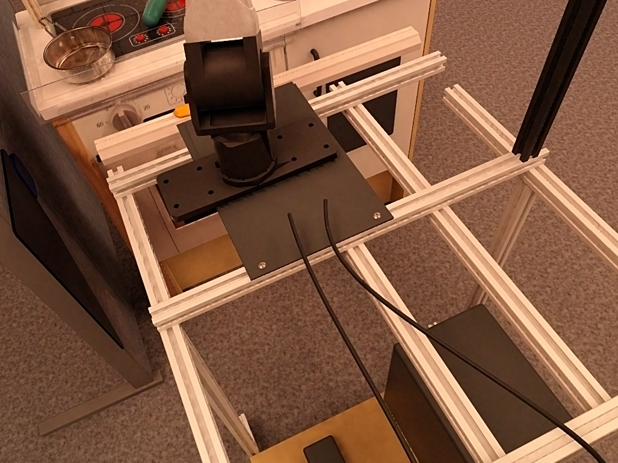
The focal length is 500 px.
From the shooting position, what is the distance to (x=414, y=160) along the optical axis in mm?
1443

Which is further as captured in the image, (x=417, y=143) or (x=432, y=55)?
(x=417, y=143)

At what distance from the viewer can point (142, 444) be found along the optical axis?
102.7cm

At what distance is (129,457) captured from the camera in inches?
39.83

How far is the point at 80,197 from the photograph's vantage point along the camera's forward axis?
3.792 ft

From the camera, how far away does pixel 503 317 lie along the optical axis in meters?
1.15

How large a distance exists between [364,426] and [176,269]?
1.808ft

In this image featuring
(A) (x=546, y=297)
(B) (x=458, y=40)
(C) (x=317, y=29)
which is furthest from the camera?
(B) (x=458, y=40)

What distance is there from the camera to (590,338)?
1111 millimetres

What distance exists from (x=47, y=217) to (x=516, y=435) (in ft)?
2.50

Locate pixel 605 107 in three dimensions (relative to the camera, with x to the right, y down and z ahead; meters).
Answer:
(0.852, -0.357, 1.515)

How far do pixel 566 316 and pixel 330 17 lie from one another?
32.42 inches

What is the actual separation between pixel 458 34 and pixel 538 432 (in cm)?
145.0

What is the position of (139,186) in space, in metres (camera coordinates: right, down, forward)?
(-0.204, -0.055, 0.600)

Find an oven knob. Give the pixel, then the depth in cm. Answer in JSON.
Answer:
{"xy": [119, 114], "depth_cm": 72.7}

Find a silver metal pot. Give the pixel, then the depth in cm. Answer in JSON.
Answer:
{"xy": [85, 49], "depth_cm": 74.7}

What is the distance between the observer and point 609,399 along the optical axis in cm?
41.3

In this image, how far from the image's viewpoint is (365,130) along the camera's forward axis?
2.098 feet

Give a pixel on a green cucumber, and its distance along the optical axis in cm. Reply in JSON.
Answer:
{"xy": [154, 5], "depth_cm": 76.1}

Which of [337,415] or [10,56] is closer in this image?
[337,415]
